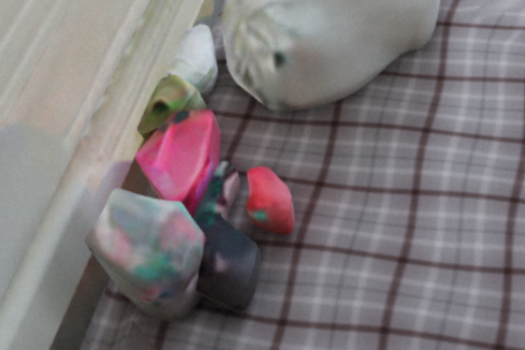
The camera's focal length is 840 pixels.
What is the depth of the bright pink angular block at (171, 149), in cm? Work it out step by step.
True span ≈ 5.6 cm
Edges: (149, 139), (214, 170)
Span in the image = √((214 − 149)² + (170 − 139)²) = 72 px
Distance = focal length × true span ÷ span in the image = 840 × 5.6 ÷ 72 = 65.3 cm
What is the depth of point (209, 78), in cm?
71.7
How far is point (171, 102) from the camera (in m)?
0.688
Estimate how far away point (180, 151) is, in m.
0.645
